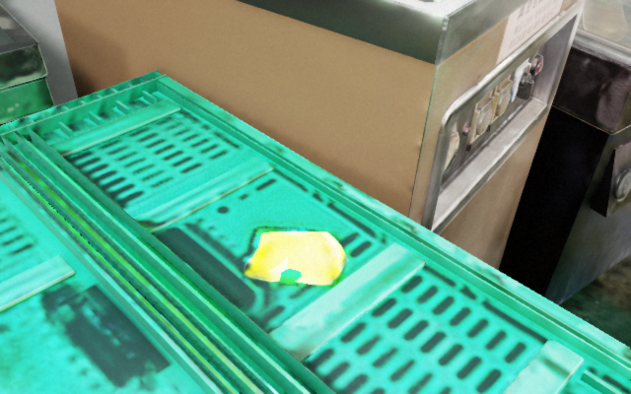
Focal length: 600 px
The front-to-back separation from the yellow scrap seen at (275, 252) back to the spot at (604, 73) is 427 mm.
Judging by eye, the spot at (617, 160) is 1007 mm from the camera.
Seen from the camera, of the spot at (615, 131) and the spot at (112, 158) the further one is the spot at (615, 131).
